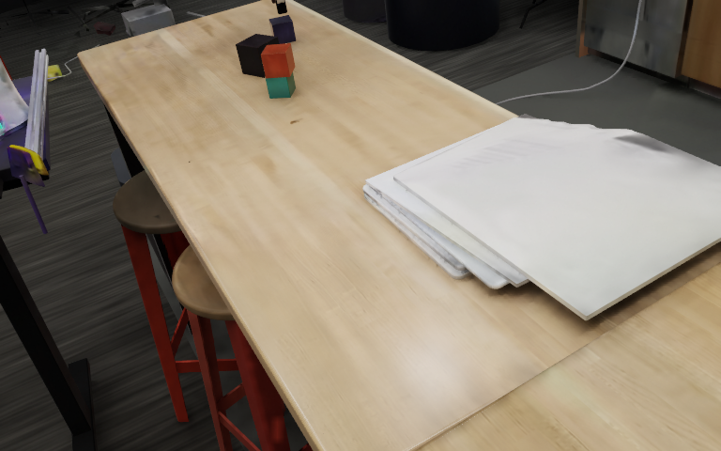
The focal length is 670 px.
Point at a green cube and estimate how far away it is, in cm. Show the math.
Position in the image: (284, 87)
Edges: (267, 90), (294, 84)
Size in pixels = √((294 - 267)² + (90 - 84)²) = 28 px
Real size ≈ 5.8 cm
Distance from the camera = focal length × real size / size in pixels = 670 × 5.8 / 28 = 138.8 cm
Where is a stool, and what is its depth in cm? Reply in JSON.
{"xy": [139, 202], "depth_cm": 164.6}
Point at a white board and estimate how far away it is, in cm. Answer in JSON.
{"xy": [486, 277], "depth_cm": 79.3}
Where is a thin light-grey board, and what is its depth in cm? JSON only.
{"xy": [459, 275], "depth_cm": 82.7}
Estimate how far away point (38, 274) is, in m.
2.674
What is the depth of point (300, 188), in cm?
105.6
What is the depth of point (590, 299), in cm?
72.2
